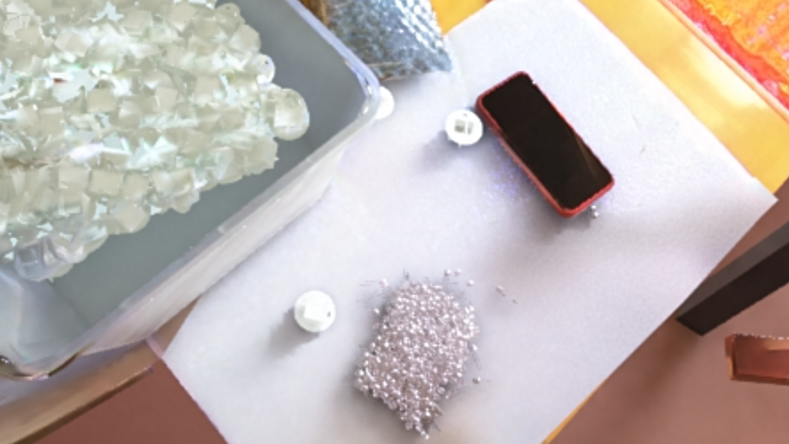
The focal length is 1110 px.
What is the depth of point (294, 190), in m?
0.852
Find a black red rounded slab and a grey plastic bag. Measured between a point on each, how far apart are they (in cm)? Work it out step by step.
Black red rounded slab: pixel (526, 119), depth ≈ 100.7 cm
Grey plastic bag: pixel (381, 0), depth ≈ 102.2 cm
Offset in the image plane ≈ 17.1 cm
Depth offset = 102.2 - 100.7 = 1.5 cm
Straight-line distance = sqrt(offset in the image plane^2 + depth offset^2) = sqrt(17.1^2 + 1.5^2) = 17.2 cm
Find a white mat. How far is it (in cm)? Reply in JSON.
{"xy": [638, 253], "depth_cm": 98.6}
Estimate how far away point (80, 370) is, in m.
0.836
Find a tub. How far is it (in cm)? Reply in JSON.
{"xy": [89, 109], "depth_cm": 84.6}
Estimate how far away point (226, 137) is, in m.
0.847
